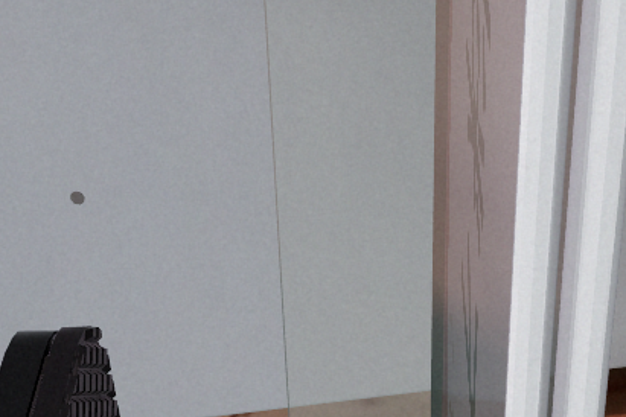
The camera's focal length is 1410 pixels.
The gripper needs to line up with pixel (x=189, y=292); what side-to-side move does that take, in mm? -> Just about 63 millimetres to the left.
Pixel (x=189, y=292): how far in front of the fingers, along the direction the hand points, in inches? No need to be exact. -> Pixel (x=189, y=292) is 9 inches ahead.
